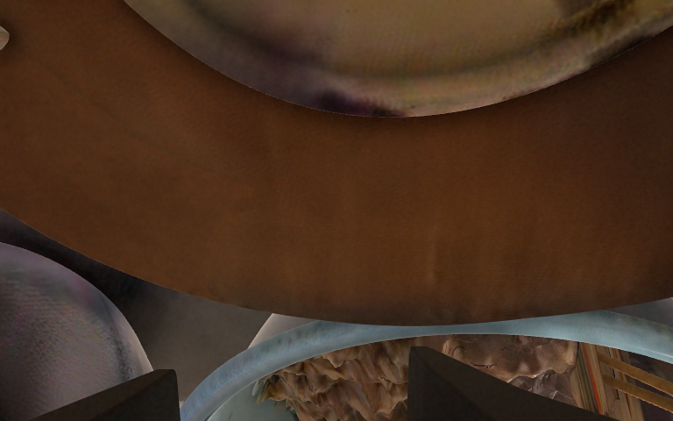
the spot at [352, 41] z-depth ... 7.2 inches
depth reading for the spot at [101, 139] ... 8.6 inches
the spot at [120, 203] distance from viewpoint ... 9.2 inches
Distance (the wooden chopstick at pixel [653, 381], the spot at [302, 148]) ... 10.0 inches
